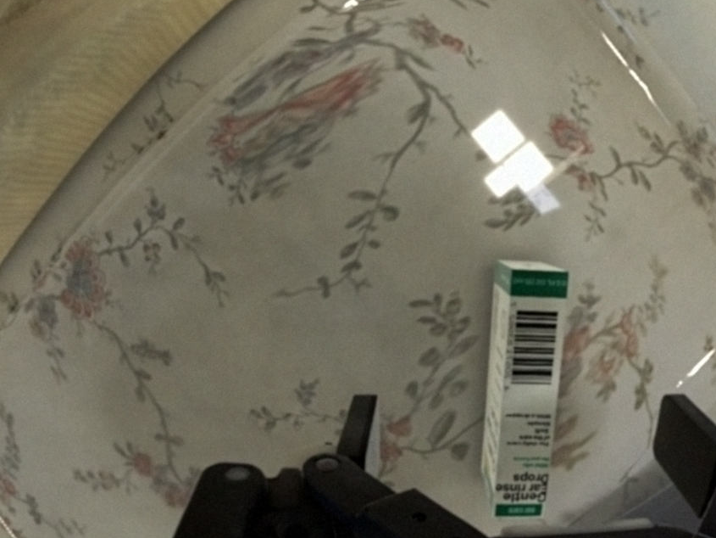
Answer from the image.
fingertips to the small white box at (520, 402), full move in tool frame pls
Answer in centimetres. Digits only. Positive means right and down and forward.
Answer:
+0.7, +1.2, +3.1
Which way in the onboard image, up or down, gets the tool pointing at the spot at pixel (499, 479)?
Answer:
down
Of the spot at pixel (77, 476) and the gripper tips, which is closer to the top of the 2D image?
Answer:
the gripper tips
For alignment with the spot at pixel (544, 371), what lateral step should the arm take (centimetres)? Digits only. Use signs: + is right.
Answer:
+1.6
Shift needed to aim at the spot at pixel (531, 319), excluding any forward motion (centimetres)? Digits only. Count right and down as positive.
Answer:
+1.0, -2.0
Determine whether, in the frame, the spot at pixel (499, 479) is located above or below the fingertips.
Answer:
below
